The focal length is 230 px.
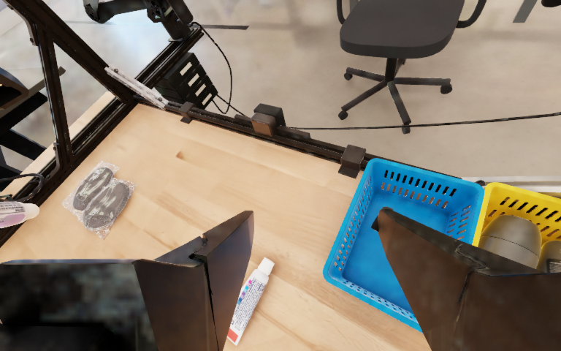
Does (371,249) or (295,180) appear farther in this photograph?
(295,180)

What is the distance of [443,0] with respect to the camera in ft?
3.39

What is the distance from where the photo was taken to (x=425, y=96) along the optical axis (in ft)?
4.53

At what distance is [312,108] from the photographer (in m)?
1.58

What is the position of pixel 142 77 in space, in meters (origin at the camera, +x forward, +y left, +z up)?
(0.658, 0.392, 0.277)

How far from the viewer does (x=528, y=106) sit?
118.6 centimetres

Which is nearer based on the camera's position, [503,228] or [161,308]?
[161,308]

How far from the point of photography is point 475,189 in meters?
0.23

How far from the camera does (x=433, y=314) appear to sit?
0.07 meters

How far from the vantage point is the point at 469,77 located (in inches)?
53.91

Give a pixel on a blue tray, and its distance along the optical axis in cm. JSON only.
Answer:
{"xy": [363, 256], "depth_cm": 28.2}

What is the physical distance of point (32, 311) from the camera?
0.04 meters

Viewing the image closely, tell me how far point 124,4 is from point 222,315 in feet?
2.85

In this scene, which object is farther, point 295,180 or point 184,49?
point 184,49

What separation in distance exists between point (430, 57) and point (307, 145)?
5.466ft

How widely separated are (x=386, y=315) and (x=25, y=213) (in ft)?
1.23

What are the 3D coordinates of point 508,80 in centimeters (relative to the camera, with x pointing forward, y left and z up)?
(129.2, -127.2, 53.3)

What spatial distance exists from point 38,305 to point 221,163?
392 millimetres
